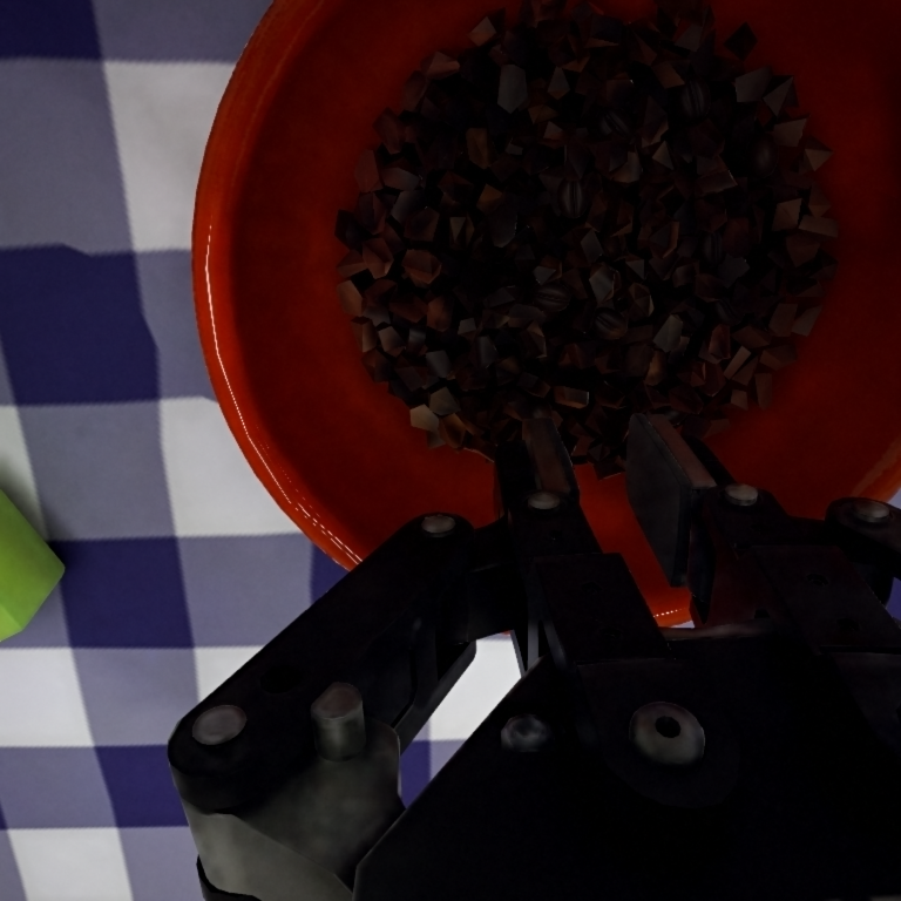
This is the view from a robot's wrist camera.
- left or right from the jaws to the coffee beans at <427, 208>: Left
- point <33, 80> L/R of the fingertips: Left
- end effector tip to point <20, 670> distance: 0.21 m
- approach-axis distance from fingertips to the coffee beans at <427, 208>: 0.03 m
- point <33, 80> depth along approach from the fingertips: 0.05 m
- measured depth of point <324, 59>: 0.14 m
- required vertical end effector shift to point <324, 59>, wrist frame: Up by 0.08 m
